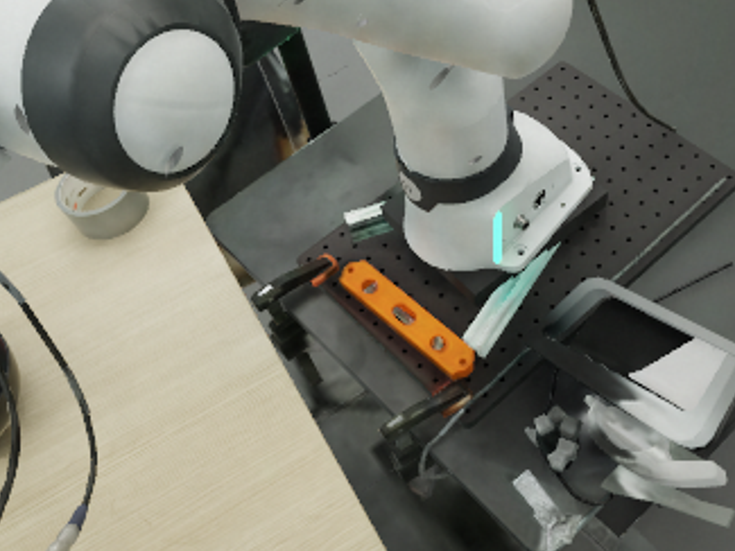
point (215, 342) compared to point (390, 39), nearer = point (390, 39)
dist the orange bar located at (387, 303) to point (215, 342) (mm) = 197
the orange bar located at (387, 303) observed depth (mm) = 941
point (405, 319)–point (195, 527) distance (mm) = 299
